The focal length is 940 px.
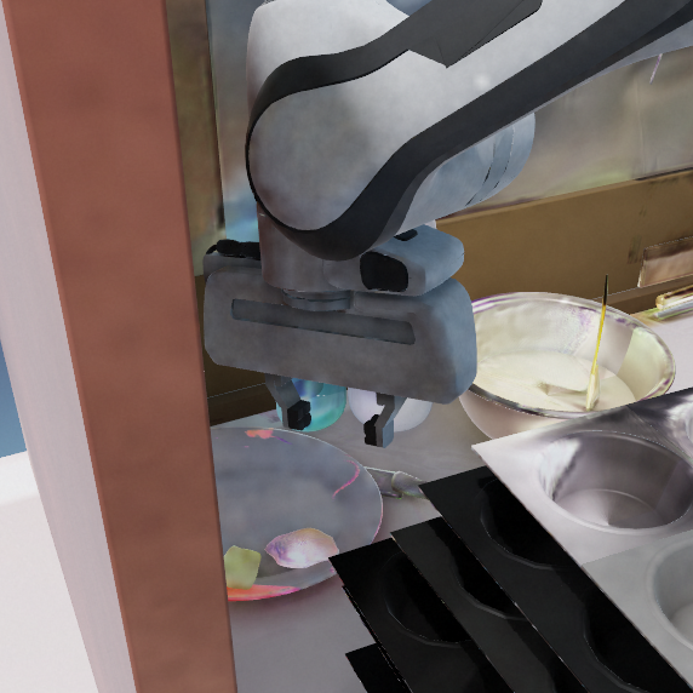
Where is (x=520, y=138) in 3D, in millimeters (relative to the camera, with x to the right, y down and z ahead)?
(95, -114, 526)

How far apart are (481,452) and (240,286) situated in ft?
0.886

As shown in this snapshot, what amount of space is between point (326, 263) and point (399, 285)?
0.156 feet

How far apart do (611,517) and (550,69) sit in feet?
0.658

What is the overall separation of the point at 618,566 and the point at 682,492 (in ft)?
0.229

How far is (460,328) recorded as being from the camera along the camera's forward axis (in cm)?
59.5

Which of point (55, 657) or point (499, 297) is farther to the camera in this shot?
point (499, 297)

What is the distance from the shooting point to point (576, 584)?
40.0cm

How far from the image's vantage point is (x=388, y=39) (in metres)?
0.418

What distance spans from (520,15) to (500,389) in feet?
1.913

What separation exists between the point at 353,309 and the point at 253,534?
0.264 meters

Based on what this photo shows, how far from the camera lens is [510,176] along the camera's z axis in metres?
0.543

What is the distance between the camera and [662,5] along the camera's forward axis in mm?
359

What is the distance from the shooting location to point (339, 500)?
2.690 feet

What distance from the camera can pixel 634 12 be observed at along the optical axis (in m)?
0.364

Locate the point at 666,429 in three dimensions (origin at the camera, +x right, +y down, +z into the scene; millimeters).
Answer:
(152, 40, 450)

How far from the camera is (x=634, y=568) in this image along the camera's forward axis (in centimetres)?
37.0

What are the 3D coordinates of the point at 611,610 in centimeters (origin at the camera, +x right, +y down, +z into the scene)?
(11.4, 11.4, 40.7)

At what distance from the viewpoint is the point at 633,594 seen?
1.176 ft
